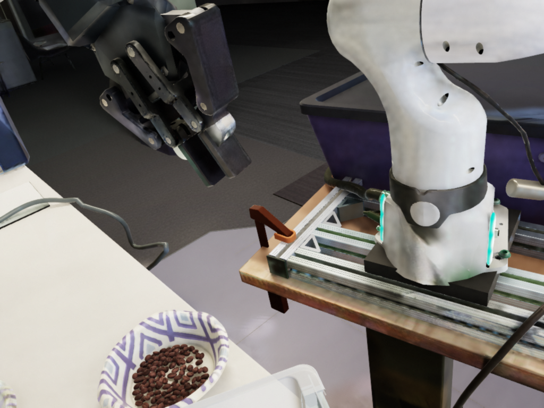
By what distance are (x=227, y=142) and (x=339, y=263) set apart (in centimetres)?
43.5

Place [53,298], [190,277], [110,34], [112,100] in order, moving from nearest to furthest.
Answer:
[110,34] < [112,100] < [53,298] < [190,277]

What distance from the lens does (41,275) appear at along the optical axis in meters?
0.754

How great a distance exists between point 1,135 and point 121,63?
1073 mm

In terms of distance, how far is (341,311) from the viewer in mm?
677

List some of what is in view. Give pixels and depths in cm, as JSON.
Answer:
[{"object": "thick cord", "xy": [330, 180], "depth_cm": 92.3}]

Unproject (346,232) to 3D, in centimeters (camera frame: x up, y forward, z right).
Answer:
(-4.9, 75.9, 12.7)

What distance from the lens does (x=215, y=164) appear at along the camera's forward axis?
0.329 metres

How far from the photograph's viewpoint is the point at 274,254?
0.745 m

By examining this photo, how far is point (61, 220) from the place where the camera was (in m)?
0.913

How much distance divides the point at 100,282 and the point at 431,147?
0.532 m

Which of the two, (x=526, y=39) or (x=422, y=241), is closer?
(x=526, y=39)

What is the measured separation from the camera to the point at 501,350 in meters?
0.536

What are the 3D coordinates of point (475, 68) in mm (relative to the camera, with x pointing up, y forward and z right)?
(269, 884, 403)

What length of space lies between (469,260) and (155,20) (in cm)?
49.3

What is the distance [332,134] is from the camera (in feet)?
2.840

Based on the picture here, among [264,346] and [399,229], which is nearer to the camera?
[399,229]

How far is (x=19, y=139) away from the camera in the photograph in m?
1.225
